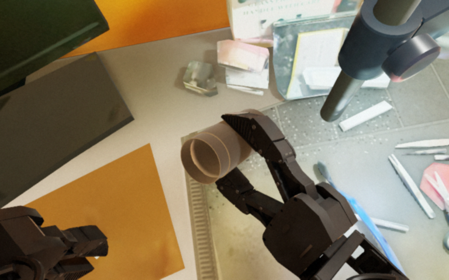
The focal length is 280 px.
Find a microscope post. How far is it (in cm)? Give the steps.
Position in the image: (335, 106)
Edge pixels: (329, 92), (349, 103)
Size in the image = sqrt((349 - 329)^2 + (103 - 92)^2) = 23 px
Physical size ≈ 3.1 cm
Depth = focal length * physical size / size in the image = 280 * 3.1 / 23 = 37.7 cm
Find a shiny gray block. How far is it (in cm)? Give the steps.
Position in the image: (202, 84)
Edge pixels: (197, 92), (209, 63)
Size in the image = sqrt((209 - 197)^2 + (92 - 63)^2) = 31 px
Physical size ≈ 5.3 cm
Depth = focal length * physical size / size in the image = 280 * 5.3 / 31 = 47.9 cm
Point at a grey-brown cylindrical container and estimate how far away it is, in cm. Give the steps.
Position in the image: (224, 142)
Edge pixels: (187, 172), (237, 133)
Size in the image = sqrt((237 - 187)^2 + (172 - 133)^2) = 63 px
Physical size ≈ 7.4 cm
Depth = focal length * physical size / size in the image = 280 * 7.4 / 63 = 32.9 cm
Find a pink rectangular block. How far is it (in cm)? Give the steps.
Position in the image: (227, 53)
Edge pixels: (217, 51), (266, 62)
Size in the image = sqrt((266 - 217)^2 + (62 - 51)^2) = 50 px
Physical size ≈ 8.6 cm
Depth = focal length * physical size / size in the image = 280 * 8.6 / 50 = 48.2 cm
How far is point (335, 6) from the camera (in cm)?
45.5
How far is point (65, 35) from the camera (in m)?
0.460
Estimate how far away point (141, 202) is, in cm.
43.5
